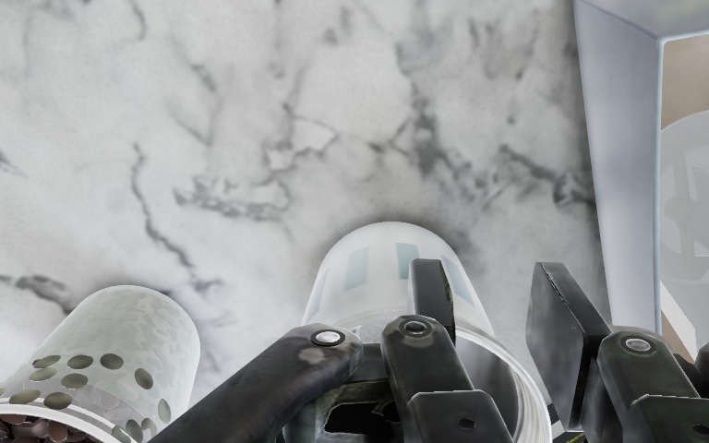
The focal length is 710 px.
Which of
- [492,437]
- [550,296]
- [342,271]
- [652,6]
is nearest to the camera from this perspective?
[492,437]

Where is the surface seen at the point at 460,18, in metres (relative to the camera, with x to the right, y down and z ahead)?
(0.044, -0.085, 0.300)

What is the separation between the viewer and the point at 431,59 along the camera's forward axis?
1.004ft

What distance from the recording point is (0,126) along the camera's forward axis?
31.8cm

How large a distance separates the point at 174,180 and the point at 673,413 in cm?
26.5

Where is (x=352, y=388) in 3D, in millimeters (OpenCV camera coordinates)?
(0, 27, 117)

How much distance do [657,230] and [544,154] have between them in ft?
0.384

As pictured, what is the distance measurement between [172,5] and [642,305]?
0.218 metres

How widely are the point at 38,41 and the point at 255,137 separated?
0.100m

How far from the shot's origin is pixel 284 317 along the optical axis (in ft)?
1.151

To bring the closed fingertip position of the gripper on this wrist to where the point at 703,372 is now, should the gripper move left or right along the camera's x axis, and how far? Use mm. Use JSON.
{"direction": "right", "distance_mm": 29}

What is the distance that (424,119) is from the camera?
0.315 metres

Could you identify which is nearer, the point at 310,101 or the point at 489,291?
the point at 310,101

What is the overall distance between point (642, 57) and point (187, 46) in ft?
0.608

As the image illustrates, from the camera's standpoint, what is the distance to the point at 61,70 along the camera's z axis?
0.309 metres

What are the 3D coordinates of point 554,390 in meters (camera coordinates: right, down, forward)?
(0.042, 0.035, 0.148)

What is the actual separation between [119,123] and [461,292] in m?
0.168

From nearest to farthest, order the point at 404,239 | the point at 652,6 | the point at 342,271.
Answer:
the point at 652,6, the point at 342,271, the point at 404,239

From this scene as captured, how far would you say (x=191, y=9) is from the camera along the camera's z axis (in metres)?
0.299

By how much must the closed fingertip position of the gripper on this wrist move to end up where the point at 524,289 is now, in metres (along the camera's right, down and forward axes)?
(0.052, 0.015, 0.174)

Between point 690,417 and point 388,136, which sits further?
point 388,136

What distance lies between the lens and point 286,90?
311 millimetres

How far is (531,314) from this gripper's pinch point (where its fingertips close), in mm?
13

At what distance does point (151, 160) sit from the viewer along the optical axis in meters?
0.323

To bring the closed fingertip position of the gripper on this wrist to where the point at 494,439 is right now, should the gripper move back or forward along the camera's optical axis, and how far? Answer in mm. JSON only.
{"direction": "back", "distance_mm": 79}

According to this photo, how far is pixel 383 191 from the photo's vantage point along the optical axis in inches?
12.89

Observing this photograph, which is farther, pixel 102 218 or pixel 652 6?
pixel 102 218
